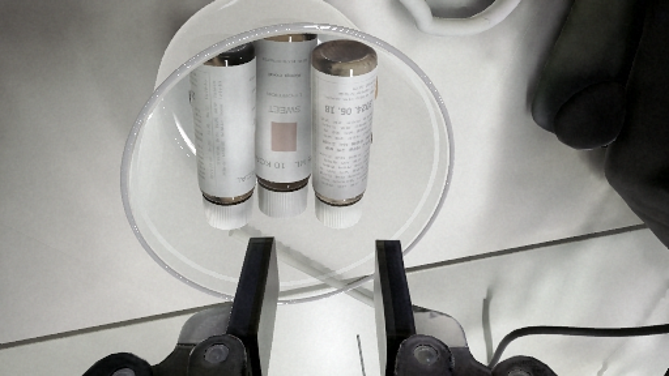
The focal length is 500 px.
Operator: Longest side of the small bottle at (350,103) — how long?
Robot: 0.08 m
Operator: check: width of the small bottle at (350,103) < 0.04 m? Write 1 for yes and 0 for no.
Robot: 1
